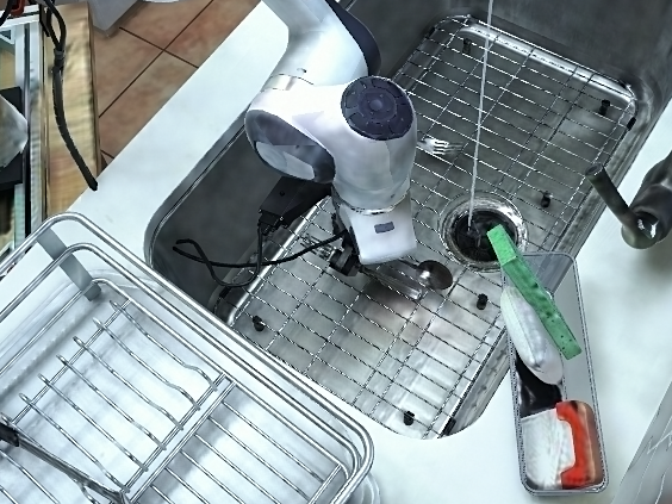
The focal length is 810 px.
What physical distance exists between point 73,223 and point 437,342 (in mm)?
483

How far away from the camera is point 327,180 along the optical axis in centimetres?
83.0

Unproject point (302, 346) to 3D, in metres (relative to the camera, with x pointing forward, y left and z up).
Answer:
(1.072, 0.045, -0.125)

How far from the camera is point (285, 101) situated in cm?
79.3

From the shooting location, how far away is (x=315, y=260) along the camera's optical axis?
113.1 cm

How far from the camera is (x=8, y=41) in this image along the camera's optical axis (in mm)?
1260

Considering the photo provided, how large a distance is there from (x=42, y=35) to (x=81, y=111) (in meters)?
0.168

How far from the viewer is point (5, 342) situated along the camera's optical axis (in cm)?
82.0

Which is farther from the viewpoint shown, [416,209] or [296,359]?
[416,209]

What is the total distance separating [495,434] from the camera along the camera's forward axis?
760 millimetres

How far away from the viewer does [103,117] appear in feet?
6.950

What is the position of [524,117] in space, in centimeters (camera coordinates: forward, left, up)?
(122.3, -28.8, 20.5)

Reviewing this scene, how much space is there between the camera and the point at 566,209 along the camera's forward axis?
114.2 centimetres

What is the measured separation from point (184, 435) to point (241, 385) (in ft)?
0.244

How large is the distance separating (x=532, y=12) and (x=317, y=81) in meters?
0.569

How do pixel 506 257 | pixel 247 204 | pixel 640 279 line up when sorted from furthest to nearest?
1. pixel 247 204
2. pixel 640 279
3. pixel 506 257

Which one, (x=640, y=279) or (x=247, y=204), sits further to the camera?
(x=247, y=204)
